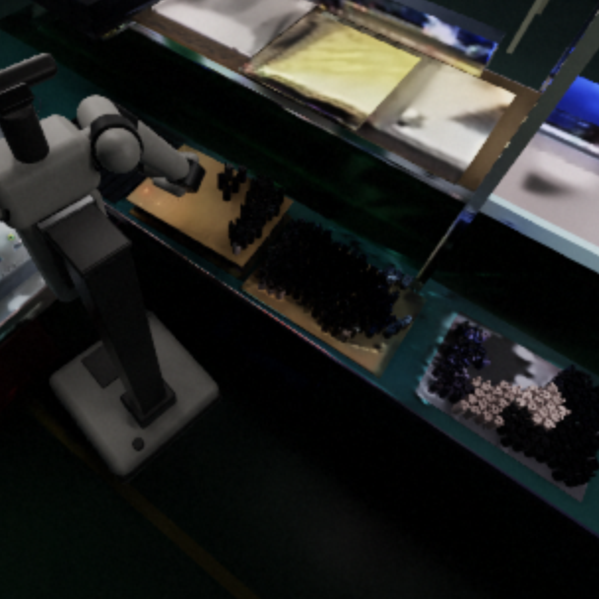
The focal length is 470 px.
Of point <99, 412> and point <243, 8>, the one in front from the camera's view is point <243, 8>.
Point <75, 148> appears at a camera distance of 2.6 feet.
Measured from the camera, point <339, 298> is 4.4 feet away.
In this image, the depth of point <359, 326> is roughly 4.3 feet.
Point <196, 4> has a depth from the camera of 4.4 feet.
